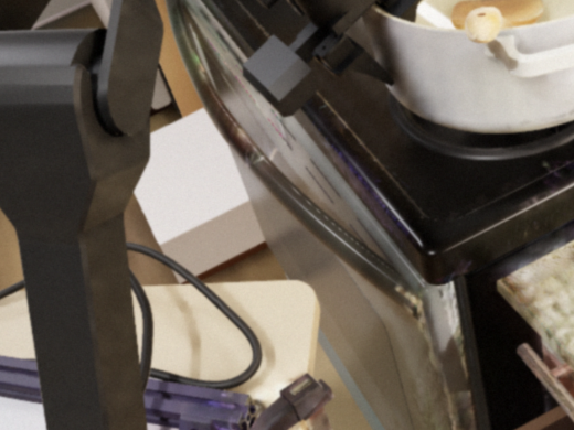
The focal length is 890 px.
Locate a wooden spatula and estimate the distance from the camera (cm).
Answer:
(478, 20), 57.4 cm

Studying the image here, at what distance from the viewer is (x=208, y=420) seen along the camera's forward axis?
0.642 m

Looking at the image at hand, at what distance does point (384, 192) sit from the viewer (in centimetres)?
75.1

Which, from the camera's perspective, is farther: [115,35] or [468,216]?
[468,216]

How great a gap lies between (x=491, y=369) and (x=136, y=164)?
20.16 inches

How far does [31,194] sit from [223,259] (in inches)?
63.73

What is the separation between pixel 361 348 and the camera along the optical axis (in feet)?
3.861

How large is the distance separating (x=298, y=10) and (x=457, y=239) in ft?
0.706

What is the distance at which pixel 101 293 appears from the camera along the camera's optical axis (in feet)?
1.350

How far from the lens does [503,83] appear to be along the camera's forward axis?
26.00 inches

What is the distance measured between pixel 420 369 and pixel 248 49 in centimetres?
38.7

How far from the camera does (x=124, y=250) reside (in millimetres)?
427

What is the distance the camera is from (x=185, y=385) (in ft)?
2.195

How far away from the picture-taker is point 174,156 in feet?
6.923

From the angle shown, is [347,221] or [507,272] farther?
[347,221]

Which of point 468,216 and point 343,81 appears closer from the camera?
point 468,216

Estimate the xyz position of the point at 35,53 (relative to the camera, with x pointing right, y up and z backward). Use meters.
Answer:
(-0.106, 0.068, -0.375)

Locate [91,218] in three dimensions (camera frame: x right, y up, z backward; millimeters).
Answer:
(-87, -2, -395)
